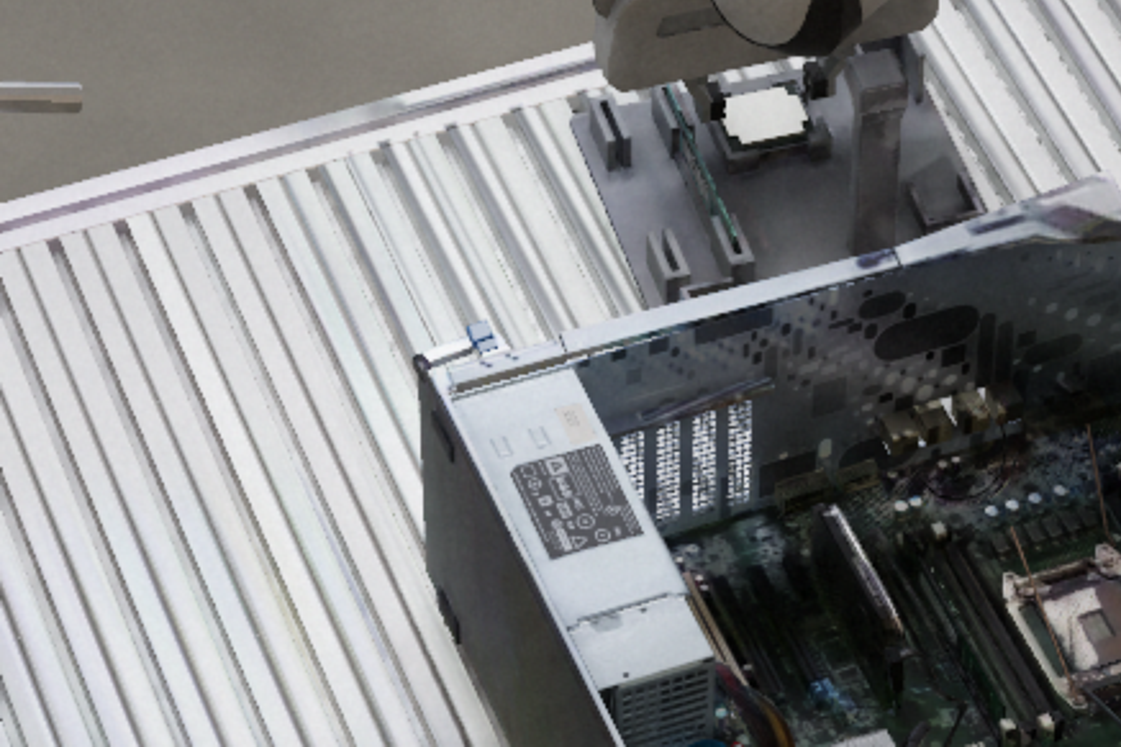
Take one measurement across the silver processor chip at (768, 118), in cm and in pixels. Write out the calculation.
Physical size ≈ 5.2 cm
Opposite edges: (720, 128), (805, 111)
Apparent size = √((805 − 720)² + (128 − 111)²) = 87 px
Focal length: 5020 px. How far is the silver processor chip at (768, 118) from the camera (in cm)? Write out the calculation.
Depth = focal length × physical size ÷ apparent size = 5020 × 5.2 ÷ 87 = 300.0 cm
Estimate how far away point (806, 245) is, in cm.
289.7
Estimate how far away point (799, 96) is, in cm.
297.1
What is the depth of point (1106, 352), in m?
2.750
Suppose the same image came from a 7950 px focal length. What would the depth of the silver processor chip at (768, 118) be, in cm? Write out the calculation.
Depth = focal length × physical size ÷ apparent size = 7950 × 5.2 ÷ 87 = 475.2 cm
